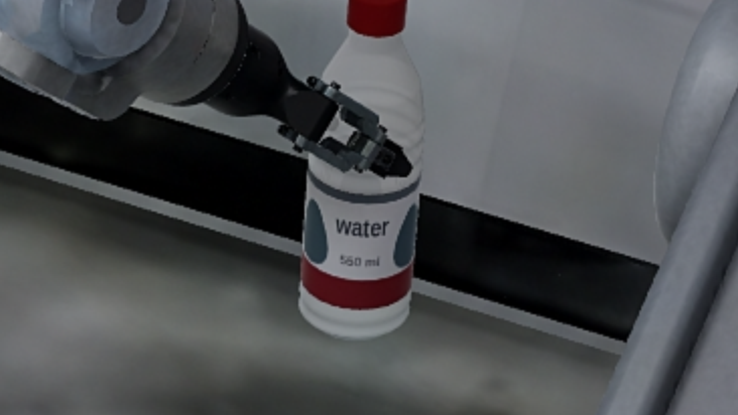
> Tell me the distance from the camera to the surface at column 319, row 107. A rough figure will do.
2.2 metres
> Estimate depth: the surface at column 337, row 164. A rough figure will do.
2.2 metres
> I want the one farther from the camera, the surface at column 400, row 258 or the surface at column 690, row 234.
The surface at column 400, row 258
